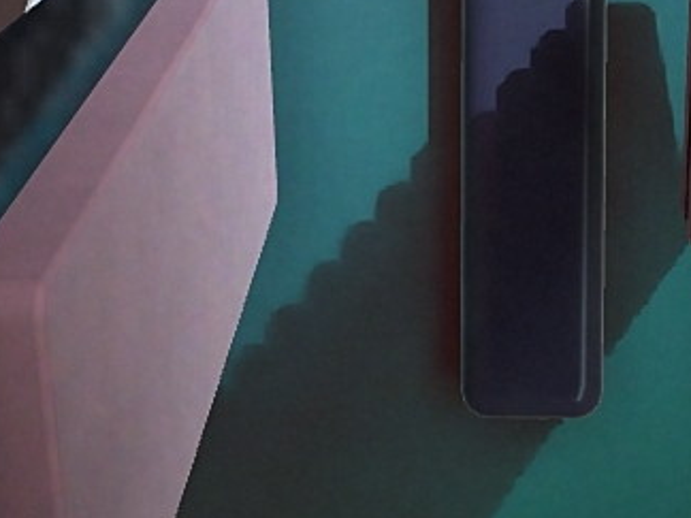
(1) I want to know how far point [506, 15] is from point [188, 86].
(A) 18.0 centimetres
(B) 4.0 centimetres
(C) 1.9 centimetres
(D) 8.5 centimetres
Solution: B
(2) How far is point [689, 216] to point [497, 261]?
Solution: 1.7 centimetres
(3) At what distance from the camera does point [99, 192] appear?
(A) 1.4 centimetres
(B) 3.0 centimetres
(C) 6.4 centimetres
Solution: C
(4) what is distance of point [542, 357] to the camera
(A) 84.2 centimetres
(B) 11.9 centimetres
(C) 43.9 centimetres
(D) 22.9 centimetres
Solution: B
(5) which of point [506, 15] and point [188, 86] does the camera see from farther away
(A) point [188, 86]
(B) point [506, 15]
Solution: B
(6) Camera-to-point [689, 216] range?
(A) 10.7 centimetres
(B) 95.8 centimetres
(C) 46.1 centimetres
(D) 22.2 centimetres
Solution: A
